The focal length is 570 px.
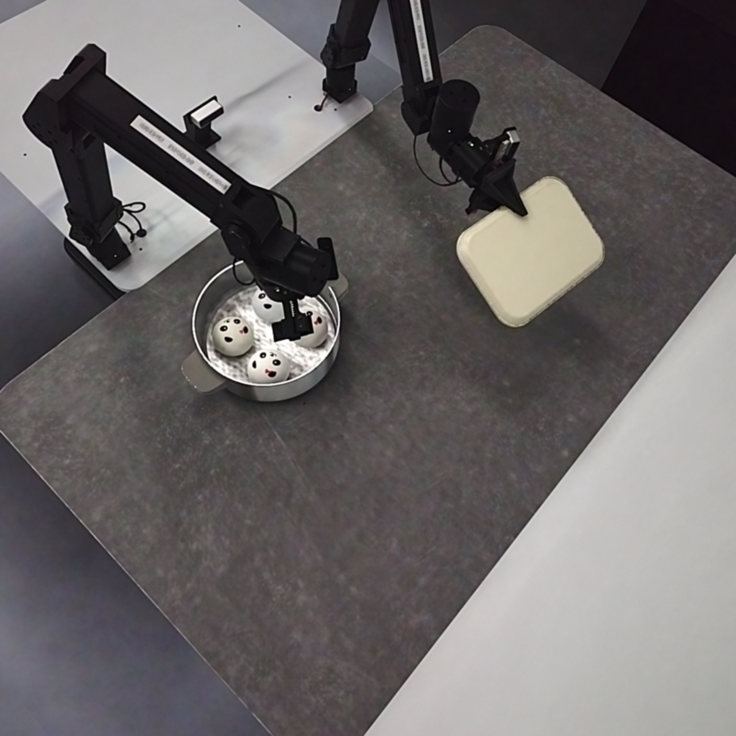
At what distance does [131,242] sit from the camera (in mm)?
1056

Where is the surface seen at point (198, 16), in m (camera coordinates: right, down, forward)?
(-0.388, -0.805, 1.296)

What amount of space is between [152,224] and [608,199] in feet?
3.010

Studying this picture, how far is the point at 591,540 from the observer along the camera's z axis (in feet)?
1.816

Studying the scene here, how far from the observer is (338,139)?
1.192m

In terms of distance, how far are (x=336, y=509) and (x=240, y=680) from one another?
269 millimetres

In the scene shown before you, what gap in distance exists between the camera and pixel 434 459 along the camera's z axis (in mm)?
934

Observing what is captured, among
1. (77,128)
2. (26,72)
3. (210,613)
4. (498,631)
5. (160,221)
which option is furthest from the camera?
(26,72)

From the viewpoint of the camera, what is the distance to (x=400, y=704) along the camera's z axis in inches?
28.74

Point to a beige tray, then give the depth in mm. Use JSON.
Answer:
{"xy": [501, 266], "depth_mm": 863}

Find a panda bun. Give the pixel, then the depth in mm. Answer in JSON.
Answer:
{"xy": [227, 330], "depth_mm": 947}

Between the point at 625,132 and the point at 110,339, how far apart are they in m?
1.154

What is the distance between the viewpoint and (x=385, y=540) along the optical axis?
2.884 feet

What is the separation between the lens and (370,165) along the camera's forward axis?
1170 millimetres

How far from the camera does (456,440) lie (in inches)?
37.39

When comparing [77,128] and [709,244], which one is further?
[709,244]

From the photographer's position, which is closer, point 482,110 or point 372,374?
point 372,374

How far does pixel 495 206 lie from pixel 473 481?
44.3cm

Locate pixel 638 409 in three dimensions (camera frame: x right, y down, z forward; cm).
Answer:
(39.3, 6.1, 82.2)
